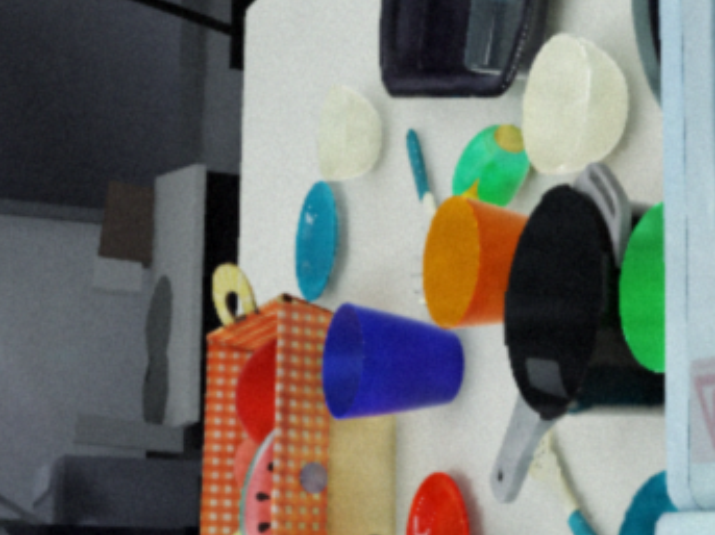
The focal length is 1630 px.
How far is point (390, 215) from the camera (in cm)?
125.3
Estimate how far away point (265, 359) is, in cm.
122.2
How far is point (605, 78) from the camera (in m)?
0.92
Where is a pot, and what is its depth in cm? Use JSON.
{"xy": [545, 304], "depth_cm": 87.7}
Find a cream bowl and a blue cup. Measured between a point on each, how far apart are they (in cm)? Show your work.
Cream bowl: at (570, 73), depth ~ 97.6 cm
Blue cup: at (376, 375), depth ~ 105.8 cm
Difference in the image plane ~ 22.6 cm
Depth difference = 105.8 - 97.6 = 8.2 cm
Total distance = sqrt(difference in the image plane**2 + depth difference**2) = sqrt(22.6**2 + 8.2**2) = 24.0 cm
